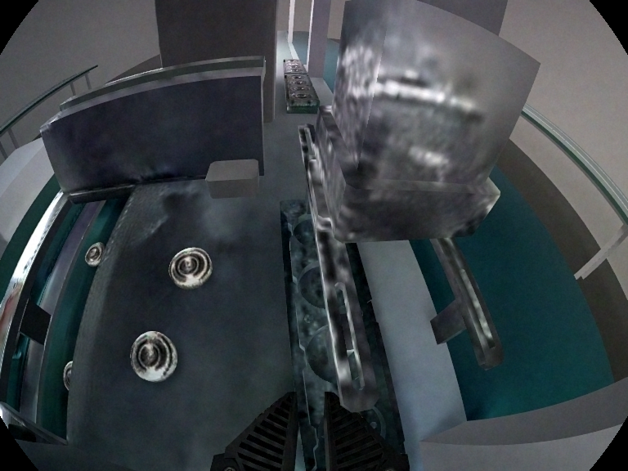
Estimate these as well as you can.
How far must the fingertips go to be at the round metal disc seen at (152,360) (centimeters)? Round it. Spell it out.
=> Eleven centimetres.
